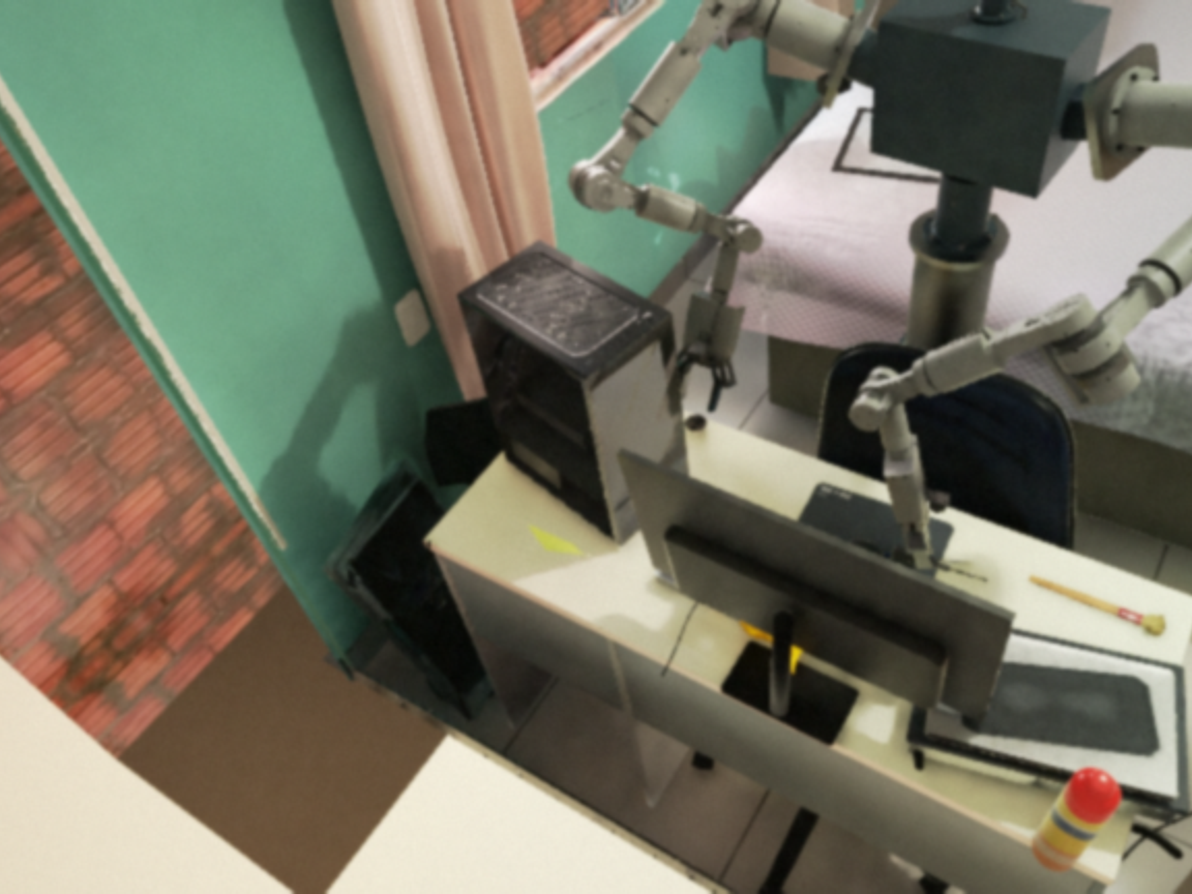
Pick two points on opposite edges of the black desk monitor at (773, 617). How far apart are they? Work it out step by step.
Actual size ≈ 53.8 cm
Opposite edges: (651, 566), (988, 707)
Size in pixels = √((988 - 651)² + (707 - 566)²) = 365 px
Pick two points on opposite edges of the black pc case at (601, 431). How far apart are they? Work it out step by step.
Actual size ≈ 51.7 cm
Opposite edges: (545, 242), (633, 535)
Size in pixels = √((633 - 545)² + (535 - 242)²) = 306 px
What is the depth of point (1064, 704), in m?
1.400
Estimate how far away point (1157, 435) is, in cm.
211.8
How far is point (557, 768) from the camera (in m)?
2.286
